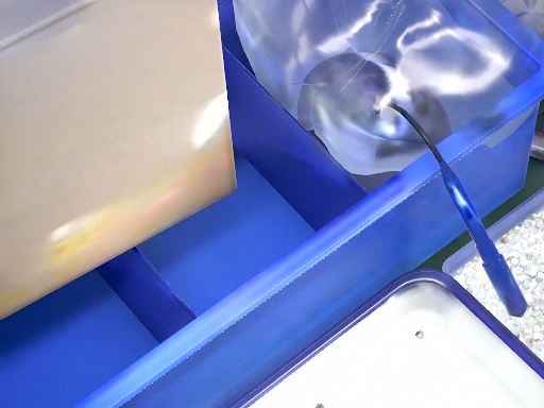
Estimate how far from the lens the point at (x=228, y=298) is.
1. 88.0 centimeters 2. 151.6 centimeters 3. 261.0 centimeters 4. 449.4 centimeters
1

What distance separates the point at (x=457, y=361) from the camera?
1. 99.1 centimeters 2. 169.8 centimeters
1

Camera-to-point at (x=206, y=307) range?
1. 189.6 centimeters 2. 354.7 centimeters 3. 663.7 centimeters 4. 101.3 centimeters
4

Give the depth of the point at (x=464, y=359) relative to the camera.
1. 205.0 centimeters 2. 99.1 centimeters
2

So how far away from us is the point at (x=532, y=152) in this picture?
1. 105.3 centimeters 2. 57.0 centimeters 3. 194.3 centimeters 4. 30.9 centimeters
1

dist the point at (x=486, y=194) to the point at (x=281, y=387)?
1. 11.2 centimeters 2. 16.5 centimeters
2

